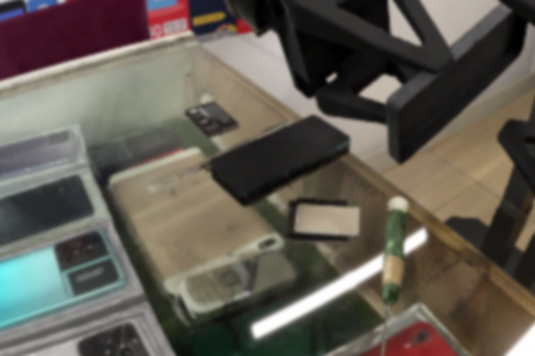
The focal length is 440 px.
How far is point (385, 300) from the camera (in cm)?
22.4
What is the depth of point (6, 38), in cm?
58.5
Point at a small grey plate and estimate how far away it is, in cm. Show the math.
Location: (305, 225)
Endpoints: (286, 220), (359, 220)
Size in the image = 359 - 286 = 73 px
True size ≈ 5.1 cm
Distance = focal length · true size / size in the image = 440 · 5.1 / 73 = 30.7 cm
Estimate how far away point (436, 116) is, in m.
0.22
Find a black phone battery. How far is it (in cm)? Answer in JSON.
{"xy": [217, 117], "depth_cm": 42.1}
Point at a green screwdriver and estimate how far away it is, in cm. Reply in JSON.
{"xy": [397, 239], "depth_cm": 25.7}
